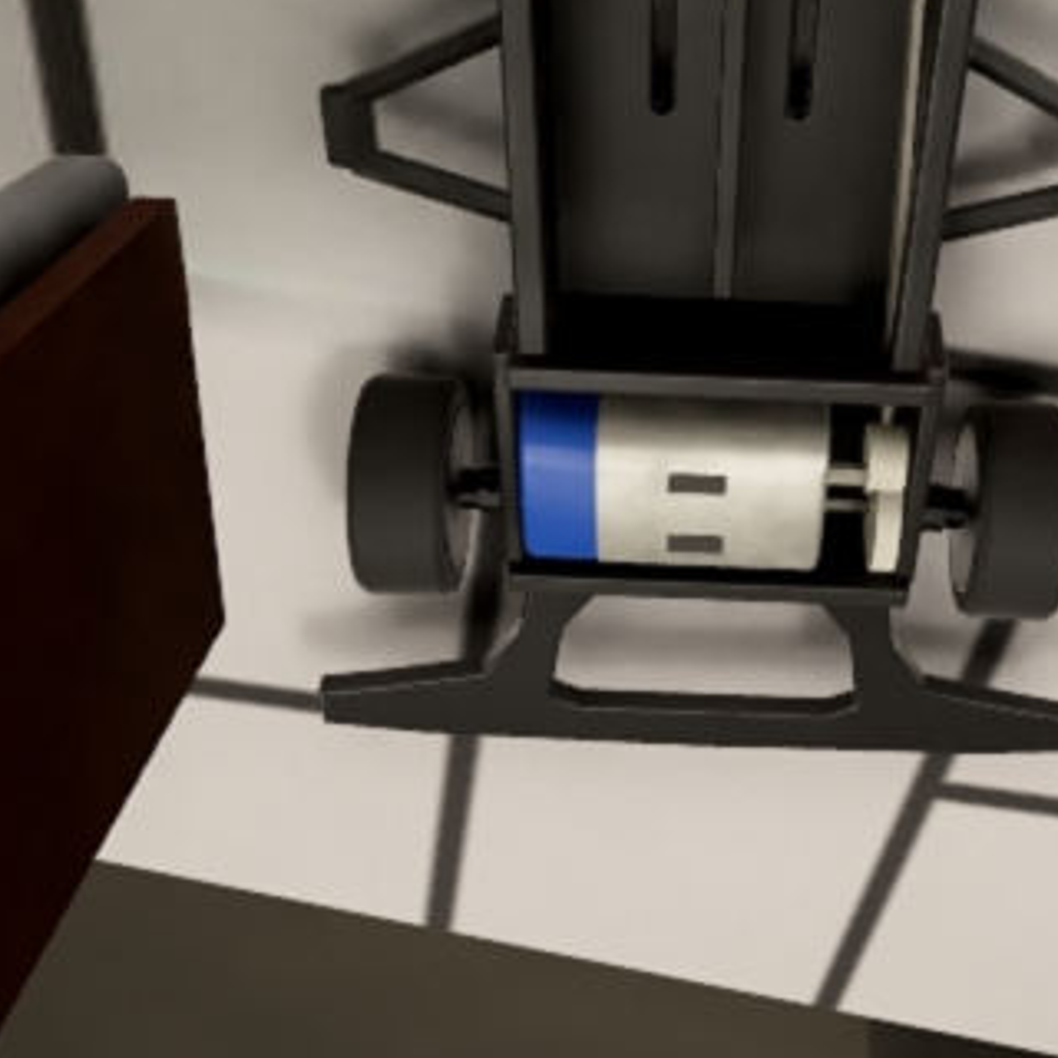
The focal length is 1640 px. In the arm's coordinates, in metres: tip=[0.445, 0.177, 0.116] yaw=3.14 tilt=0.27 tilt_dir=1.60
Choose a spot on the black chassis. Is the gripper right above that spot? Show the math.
Black chassis: at (778, 342)
Spot straight below the gripper: (726, 12)
Gap right in the picture ≈ 0.006 m
Gap up in the picture ≈ -0.029 m
Picture right, in the arm's axes = (cos(yaw), sin(yaw)) = (cos(3.14), sin(3.14)) = (-1.000, 0.002)
Picture up, in the arm's axes = (-sin(yaw), cos(yaw)) = (-0.002, -1.000)
Move = gap right * picture right + gap up * picture up = 0.006 * (-1.000, 0.002) + (-0.029) * (-0.002, -1.000) = (-0.006, 0.029) m
Goal = tip + move = (0.445, 0.177) + (-0.006, 0.029) = (0.439, 0.206) m
Length of the move = sqrt((-0.006)^2 + 0.029^2) = 0.030 m
Lined up (within 0.02 m)? 0.030 >= 0.02, so no
